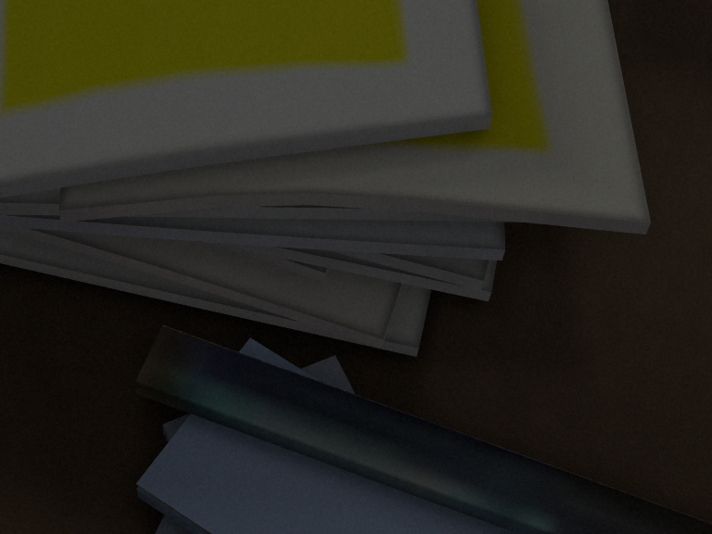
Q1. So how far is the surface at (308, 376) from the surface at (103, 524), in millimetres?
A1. 50 millimeters

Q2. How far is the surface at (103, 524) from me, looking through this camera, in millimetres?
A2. 310 millimeters

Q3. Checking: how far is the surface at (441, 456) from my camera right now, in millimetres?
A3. 300 millimeters

